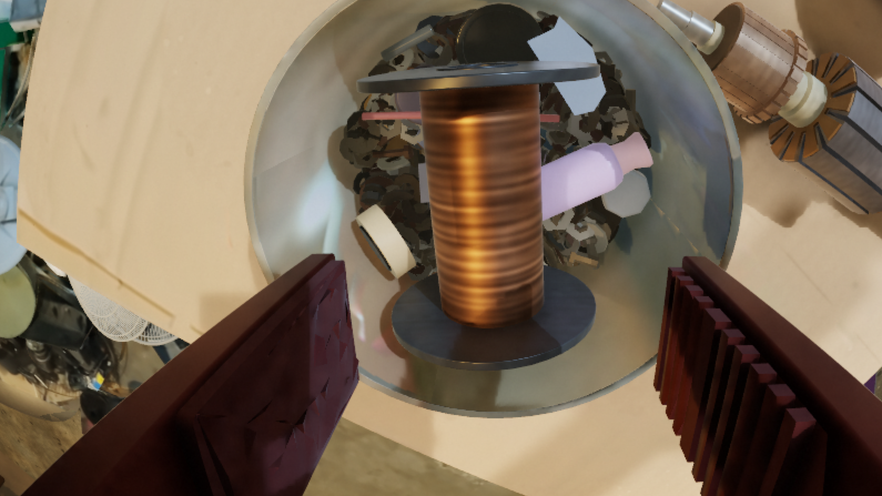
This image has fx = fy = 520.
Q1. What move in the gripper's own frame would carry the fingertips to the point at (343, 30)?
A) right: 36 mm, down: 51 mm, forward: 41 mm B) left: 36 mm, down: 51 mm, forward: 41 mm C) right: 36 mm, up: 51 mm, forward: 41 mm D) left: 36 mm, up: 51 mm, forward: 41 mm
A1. D

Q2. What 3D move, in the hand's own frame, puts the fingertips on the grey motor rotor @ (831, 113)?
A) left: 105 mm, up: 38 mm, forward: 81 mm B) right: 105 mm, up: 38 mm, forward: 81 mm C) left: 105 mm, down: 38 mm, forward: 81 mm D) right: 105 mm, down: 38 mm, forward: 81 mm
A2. B

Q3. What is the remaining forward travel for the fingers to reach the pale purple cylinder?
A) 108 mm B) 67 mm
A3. B

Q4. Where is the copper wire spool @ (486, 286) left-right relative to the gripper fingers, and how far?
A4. left: 6 mm

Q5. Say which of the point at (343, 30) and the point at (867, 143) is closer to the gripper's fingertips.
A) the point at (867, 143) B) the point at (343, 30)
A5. B

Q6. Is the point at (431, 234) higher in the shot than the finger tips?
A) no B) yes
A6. B

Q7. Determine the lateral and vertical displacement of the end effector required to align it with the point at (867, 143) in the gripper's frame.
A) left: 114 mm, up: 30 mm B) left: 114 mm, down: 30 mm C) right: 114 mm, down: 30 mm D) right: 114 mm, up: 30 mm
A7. D

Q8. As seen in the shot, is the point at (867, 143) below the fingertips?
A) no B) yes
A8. A

